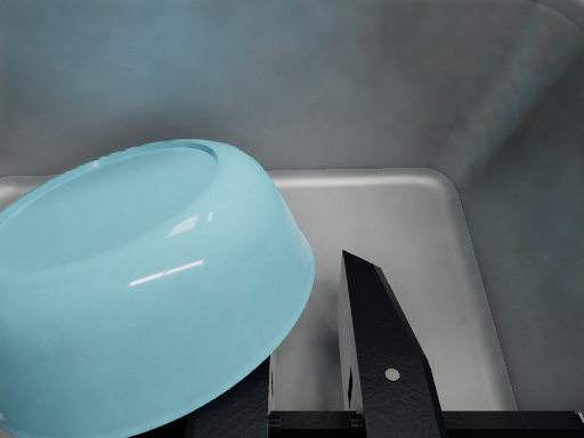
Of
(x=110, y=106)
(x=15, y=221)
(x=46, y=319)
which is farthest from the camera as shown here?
(x=110, y=106)

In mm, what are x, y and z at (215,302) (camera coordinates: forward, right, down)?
(87, -13, 14)

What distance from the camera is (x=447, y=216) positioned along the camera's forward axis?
0.165 meters

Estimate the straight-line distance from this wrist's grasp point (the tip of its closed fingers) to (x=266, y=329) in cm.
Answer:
4.1

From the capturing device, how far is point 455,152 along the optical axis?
0.161m

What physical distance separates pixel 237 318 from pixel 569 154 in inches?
3.41

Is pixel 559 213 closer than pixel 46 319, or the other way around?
pixel 46 319

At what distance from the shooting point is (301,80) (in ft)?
0.439

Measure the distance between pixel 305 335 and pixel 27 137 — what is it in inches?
3.65

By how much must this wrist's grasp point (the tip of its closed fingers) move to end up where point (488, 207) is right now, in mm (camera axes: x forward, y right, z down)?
(17, 53, -21)

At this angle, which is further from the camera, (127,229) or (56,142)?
(56,142)

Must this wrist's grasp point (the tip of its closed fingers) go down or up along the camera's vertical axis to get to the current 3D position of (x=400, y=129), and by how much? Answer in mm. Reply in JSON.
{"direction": "up", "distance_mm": 44}

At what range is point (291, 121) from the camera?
0.479ft

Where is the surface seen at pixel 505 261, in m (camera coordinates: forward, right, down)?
(0.143, 0.059, 0.012)

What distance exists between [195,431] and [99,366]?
1.9 cm

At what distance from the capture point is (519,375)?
136 millimetres

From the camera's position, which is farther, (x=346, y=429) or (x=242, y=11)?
(x=242, y=11)

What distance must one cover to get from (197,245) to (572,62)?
9.7cm

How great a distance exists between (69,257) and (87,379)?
0.021 metres

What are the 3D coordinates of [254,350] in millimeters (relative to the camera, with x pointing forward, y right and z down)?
(92, -7, 23)

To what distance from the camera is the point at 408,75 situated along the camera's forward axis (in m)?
0.136

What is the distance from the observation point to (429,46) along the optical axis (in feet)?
0.423

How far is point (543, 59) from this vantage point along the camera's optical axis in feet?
0.418

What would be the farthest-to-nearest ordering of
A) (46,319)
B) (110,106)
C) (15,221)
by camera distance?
(110,106), (15,221), (46,319)

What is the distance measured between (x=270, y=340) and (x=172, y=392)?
1.9 centimetres

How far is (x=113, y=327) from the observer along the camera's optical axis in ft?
0.265

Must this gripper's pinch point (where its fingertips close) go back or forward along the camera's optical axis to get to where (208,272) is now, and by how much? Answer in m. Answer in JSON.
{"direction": "back", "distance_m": 0.048}
